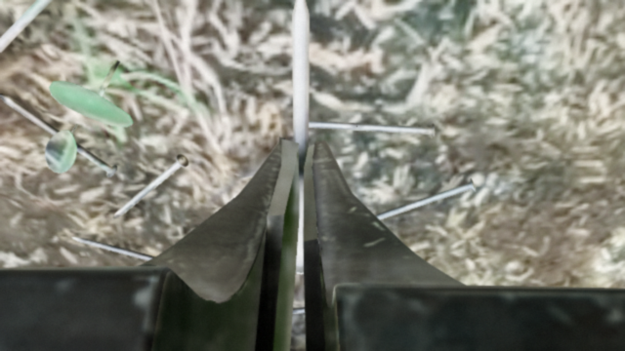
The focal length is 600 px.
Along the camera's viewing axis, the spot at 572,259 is 224 millimetres out.
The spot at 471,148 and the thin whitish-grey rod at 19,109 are 134 millimetres apart.
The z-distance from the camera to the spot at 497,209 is 208 millimetres.
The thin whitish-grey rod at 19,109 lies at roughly 170 millimetres from the camera.
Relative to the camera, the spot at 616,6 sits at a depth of 159 millimetres.
